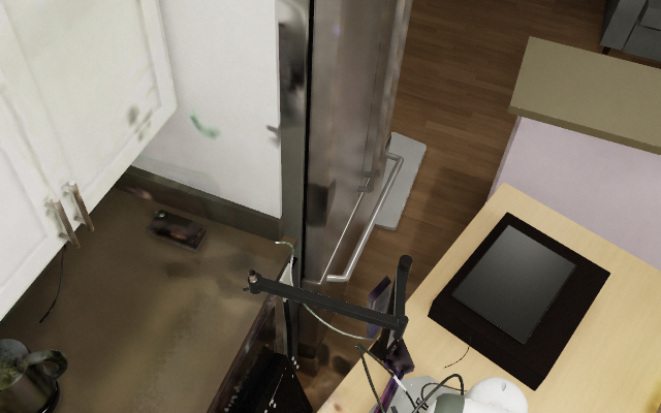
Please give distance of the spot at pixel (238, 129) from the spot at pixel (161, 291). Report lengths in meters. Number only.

0.53

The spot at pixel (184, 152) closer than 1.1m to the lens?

no

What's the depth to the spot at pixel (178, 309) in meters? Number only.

1.72

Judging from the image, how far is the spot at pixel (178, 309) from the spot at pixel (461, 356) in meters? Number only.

0.81

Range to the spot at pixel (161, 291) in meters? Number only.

1.75

